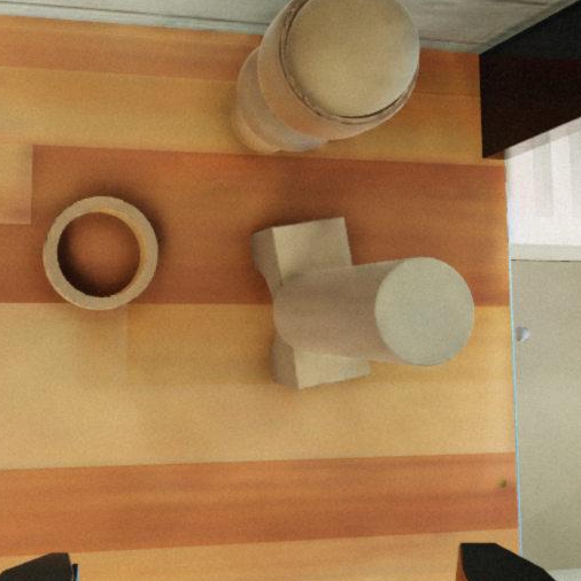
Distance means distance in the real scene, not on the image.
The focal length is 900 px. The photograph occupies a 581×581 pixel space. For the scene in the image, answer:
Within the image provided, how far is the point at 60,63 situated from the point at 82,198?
0.053m

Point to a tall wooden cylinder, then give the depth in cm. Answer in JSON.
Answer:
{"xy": [390, 312], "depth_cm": 24.3}

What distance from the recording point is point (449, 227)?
0.385 m

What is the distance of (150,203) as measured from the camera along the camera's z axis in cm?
34.6

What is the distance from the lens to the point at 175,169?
0.349 m

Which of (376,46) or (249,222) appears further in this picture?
(249,222)

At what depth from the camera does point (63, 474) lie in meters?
0.333

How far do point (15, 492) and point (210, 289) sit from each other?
103 millimetres

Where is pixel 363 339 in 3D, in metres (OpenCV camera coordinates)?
(0.020, 0.013, 0.254)

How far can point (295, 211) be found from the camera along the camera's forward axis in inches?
14.34

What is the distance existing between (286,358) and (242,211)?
62 mm

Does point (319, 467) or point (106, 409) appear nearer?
point (106, 409)

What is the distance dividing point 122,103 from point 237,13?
57 mm

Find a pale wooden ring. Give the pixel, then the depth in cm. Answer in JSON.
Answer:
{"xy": [113, 301], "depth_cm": 32.4}

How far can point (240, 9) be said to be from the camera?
331 millimetres

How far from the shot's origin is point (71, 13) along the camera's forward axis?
0.330 m

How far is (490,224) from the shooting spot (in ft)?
1.284

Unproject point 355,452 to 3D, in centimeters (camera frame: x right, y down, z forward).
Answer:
(2.5, 6.3, 36.9)
